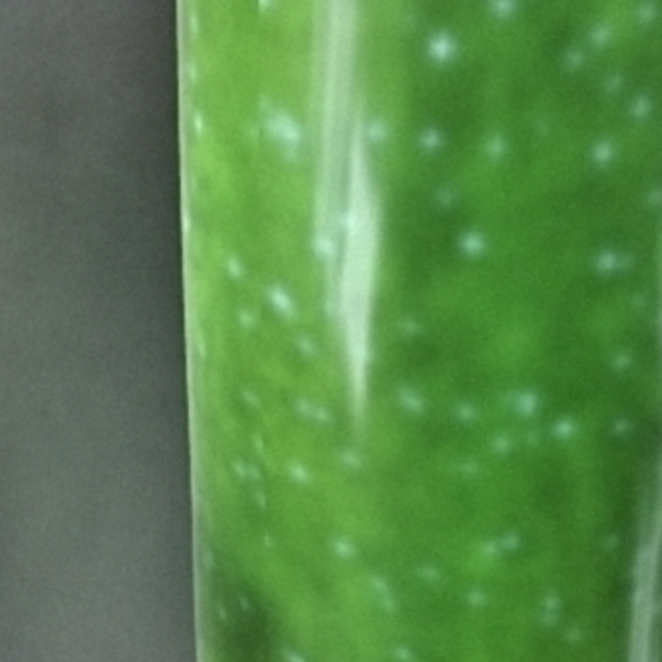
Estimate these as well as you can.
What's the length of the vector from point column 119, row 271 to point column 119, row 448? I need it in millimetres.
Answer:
17 millimetres
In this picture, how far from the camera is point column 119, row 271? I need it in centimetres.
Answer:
10.0 centimetres
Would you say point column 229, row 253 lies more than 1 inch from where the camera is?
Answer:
Yes
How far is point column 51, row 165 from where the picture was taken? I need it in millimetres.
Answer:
96 millimetres
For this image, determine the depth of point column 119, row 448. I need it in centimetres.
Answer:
10.7 centimetres
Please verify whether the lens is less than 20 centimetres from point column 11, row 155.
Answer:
Yes
